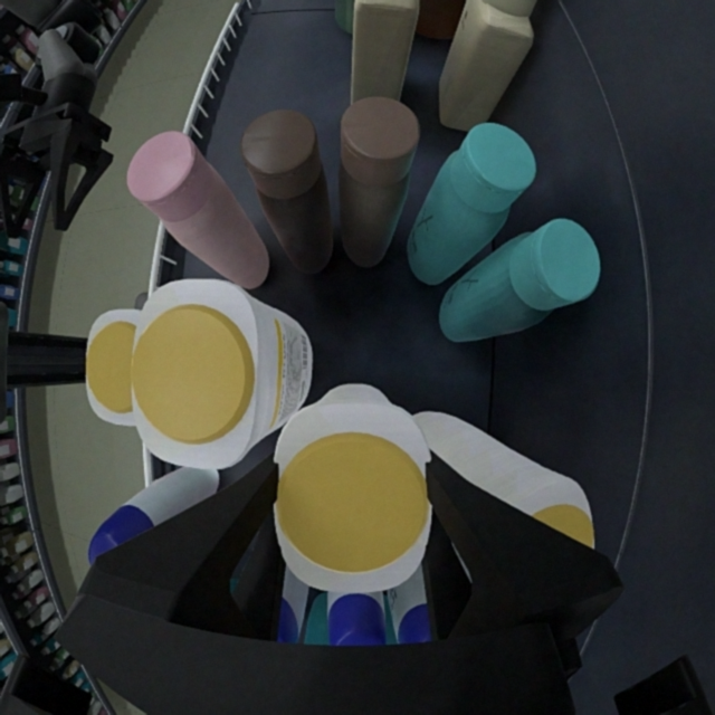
Does the beige bottle at 503,41 lie beyond 9 centimetres of the camera? Return a boolean.
Answer:
true
How far off is the teal bottle at 472,318 from whoever took this picture?
Answer:
The camera is 22.3 centimetres from the teal bottle at 472,318.
distance from camera to the pink bottle at 232,232?
Answer:
Its depth is about 19.5 centimetres.
Report the depth value at the point at 713,422.
Answer:
Depth: 8.2 centimetres.
